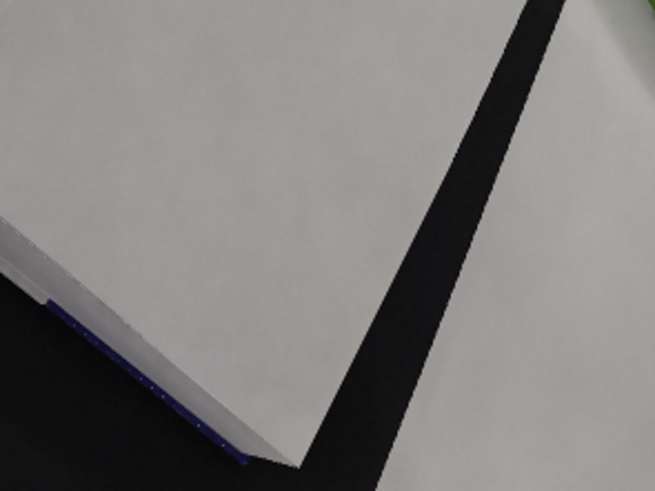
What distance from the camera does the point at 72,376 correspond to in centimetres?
34.8

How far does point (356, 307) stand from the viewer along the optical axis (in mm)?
389

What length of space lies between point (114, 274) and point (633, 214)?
35.6 cm

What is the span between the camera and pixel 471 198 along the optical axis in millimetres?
491

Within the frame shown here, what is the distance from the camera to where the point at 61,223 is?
0.997 feet

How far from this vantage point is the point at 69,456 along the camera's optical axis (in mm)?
348

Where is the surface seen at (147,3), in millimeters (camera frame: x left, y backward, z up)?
(54, -324, 73)

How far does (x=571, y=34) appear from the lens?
55.1cm

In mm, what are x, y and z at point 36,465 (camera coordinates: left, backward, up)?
(92, -339, -69)

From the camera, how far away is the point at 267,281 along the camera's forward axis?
0.360 metres

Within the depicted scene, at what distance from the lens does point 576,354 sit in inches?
21.75

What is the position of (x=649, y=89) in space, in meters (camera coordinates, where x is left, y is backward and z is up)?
(-0.175, -0.602, 0.085)

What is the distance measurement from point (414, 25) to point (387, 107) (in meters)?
0.035

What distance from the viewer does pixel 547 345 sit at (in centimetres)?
53.5

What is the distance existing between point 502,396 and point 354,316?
149 millimetres
